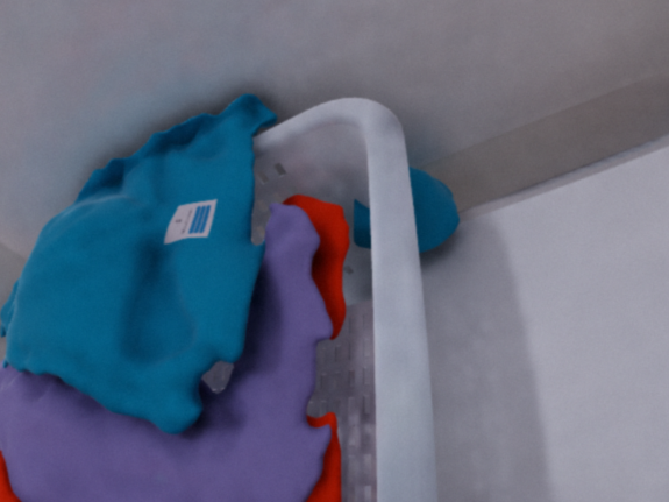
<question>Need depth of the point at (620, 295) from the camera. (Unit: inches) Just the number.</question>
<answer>6.7</answer>
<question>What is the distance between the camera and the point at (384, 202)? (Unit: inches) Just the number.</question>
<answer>5.4</answer>
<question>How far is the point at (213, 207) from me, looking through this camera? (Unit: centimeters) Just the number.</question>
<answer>18.1</answer>
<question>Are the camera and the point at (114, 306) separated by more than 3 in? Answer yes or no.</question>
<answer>yes</answer>
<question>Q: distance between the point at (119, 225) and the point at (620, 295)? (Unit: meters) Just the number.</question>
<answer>0.222</answer>
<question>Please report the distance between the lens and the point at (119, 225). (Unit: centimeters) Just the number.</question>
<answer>17.3</answer>
